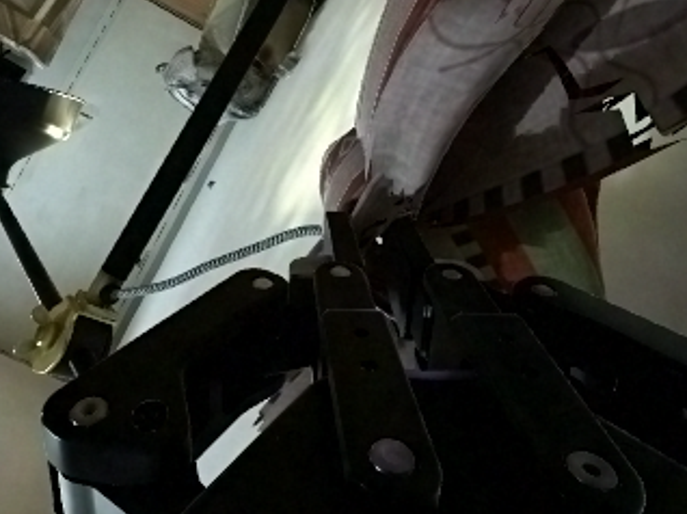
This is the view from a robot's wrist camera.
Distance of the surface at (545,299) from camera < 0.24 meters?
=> Yes
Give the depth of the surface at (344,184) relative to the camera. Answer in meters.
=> The camera is 0.18 meters from the surface at (344,184).
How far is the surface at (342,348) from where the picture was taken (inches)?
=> 4 inches from the camera.
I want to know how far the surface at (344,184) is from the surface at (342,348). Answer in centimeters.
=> Around 10 centimeters, point to point.
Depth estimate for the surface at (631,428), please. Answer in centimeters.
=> 12 centimeters, roughly.
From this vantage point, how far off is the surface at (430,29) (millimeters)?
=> Roughly 122 millimeters.
